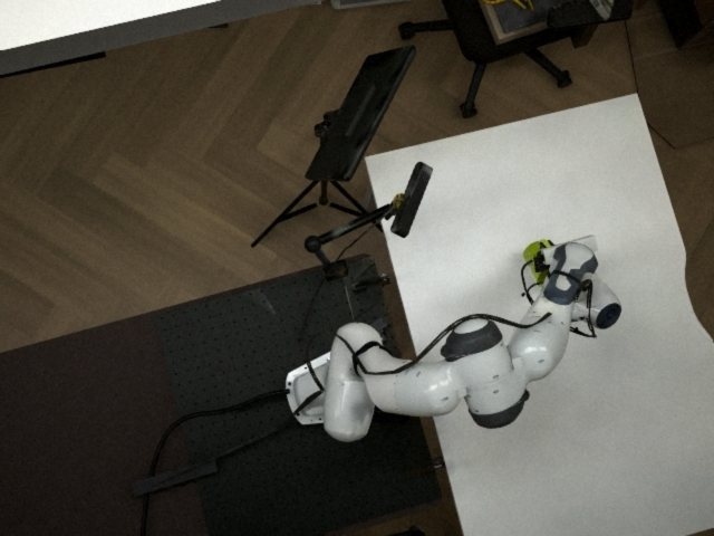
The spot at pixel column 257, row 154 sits three hundred eleven centimetres from the camera.
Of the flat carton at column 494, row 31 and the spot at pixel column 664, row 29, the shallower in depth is the flat carton at column 494, row 31.
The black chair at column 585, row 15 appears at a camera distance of two hundred fifty-five centimetres.
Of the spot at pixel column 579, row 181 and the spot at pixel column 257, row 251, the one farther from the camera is the spot at pixel column 257, row 251.
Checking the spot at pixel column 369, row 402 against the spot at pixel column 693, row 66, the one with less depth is the spot at pixel column 369, row 402.
